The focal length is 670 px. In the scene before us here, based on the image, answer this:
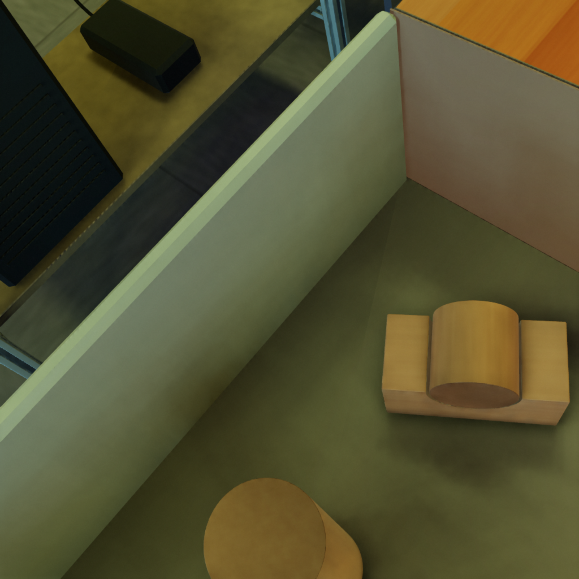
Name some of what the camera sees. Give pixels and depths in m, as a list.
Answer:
- short wooden cylinder (472, 377): 0.209 m

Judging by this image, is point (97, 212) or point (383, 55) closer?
point (383, 55)

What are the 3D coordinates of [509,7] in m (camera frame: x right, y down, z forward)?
(0.069, -0.089, 0.209)

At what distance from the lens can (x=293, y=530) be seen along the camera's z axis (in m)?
0.15

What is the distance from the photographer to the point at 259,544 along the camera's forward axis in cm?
15.6

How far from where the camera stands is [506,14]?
0.21 metres

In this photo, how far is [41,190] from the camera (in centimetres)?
61.1

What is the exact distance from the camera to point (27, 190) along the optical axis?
59.8 cm

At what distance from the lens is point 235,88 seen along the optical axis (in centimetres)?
73.0

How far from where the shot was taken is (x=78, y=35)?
2.639 ft

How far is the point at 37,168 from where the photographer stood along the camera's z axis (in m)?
0.59

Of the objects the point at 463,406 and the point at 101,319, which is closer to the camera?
the point at 101,319

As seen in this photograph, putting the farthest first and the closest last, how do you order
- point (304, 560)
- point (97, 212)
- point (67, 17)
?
point (67, 17)
point (97, 212)
point (304, 560)

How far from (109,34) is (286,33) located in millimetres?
196

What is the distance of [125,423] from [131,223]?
2.257 feet

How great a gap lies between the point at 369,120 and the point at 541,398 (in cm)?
11.3

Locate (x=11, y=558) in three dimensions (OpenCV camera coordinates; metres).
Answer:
(-0.090, 0.087, 0.216)

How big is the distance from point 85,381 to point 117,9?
67.0 centimetres
